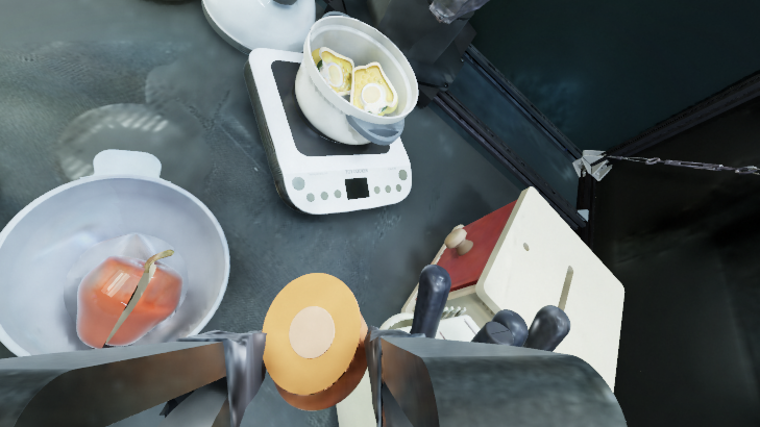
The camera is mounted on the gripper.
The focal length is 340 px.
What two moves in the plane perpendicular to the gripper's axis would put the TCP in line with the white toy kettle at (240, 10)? 10.5 cm to the left, 22.5 cm up
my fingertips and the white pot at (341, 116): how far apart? 22.9 cm
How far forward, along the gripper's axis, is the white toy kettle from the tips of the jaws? 24.6 cm
